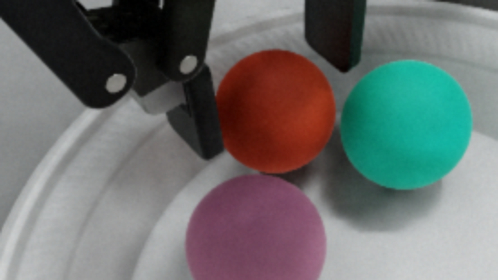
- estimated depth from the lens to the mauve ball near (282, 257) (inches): 6
